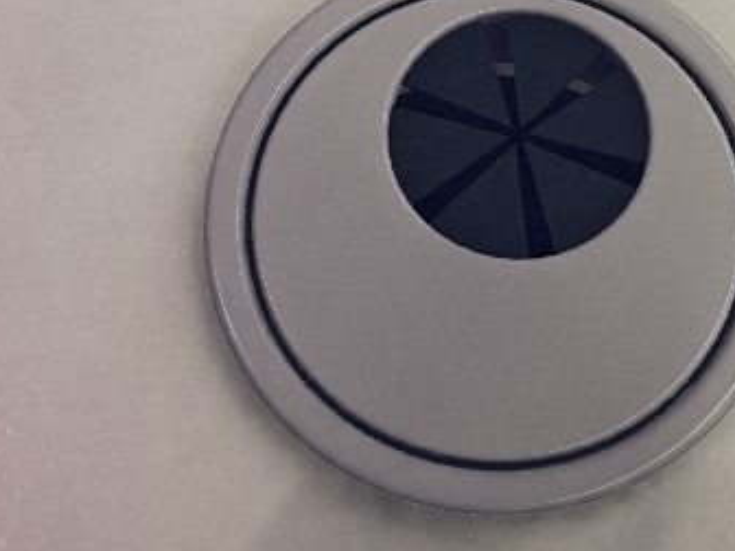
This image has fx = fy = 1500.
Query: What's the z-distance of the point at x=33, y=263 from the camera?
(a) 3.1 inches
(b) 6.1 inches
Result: b
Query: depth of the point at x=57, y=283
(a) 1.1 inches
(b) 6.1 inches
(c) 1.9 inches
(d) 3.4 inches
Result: b
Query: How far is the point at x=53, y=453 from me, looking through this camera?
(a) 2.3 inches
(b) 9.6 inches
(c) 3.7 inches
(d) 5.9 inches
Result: d
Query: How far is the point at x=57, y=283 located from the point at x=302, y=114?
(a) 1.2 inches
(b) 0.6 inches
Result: a
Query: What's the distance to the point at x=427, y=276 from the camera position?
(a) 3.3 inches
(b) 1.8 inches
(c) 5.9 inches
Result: c
